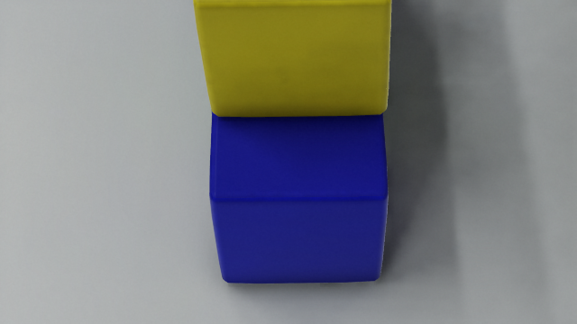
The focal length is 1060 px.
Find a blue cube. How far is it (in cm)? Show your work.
Location: (260, 177)
Opposite edges: (209, 197), (388, 197)
Apparent span = 388 - 209 = 179 px
Physical span ≈ 4.8 cm
Distance = focal length · physical span / apparent span = 1060 · 4.8 / 179 = 28.4 cm
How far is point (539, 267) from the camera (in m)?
0.326
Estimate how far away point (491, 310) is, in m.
0.318
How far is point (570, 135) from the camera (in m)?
0.354
